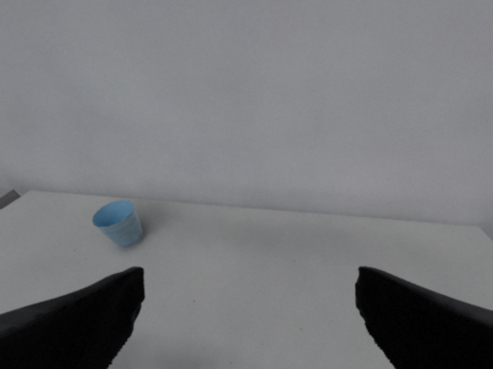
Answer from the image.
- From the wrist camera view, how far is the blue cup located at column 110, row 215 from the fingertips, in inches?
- 17.7 in
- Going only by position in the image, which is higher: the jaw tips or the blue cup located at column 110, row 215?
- the blue cup located at column 110, row 215
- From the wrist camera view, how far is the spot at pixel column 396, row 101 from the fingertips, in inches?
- 14.3 in
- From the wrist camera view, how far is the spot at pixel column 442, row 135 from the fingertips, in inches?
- 16.5 in
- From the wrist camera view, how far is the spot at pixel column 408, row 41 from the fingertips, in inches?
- 14.3 in
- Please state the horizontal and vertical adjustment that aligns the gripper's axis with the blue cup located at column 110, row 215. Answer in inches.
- 11.7 in left; 1.6 in down
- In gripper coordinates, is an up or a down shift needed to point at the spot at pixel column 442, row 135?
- up
